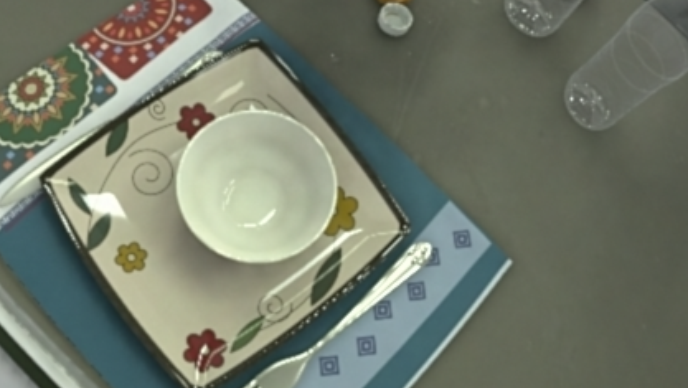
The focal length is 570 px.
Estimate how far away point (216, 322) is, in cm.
40.6
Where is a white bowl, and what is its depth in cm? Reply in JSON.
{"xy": [241, 164], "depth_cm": 43.4}
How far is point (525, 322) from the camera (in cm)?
43.8
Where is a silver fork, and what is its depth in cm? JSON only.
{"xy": [281, 387], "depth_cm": 39.7}
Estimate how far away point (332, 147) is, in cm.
45.5
